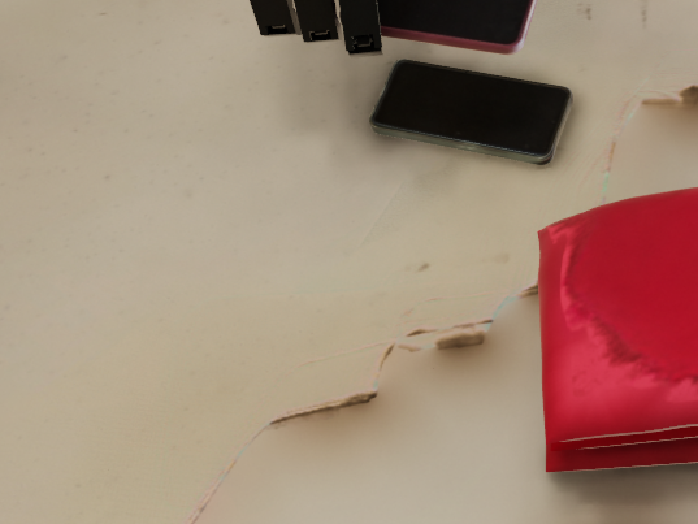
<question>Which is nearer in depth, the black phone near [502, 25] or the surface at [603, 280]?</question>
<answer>The surface at [603, 280] is the nearer one.</answer>
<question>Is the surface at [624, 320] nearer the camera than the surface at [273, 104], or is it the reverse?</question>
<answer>Closer: the surface at [624, 320]</answer>
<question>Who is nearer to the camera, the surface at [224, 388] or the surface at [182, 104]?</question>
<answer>Pretty sure it's the surface at [224, 388].</answer>
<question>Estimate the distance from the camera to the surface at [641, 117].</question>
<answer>The surface at [641, 117] sits about 44.4 inches away.</answer>
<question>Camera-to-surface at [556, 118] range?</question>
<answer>Its depth is about 44.5 inches.</answer>
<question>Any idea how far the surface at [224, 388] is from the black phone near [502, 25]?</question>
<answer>Just about 14.8 inches.</answer>
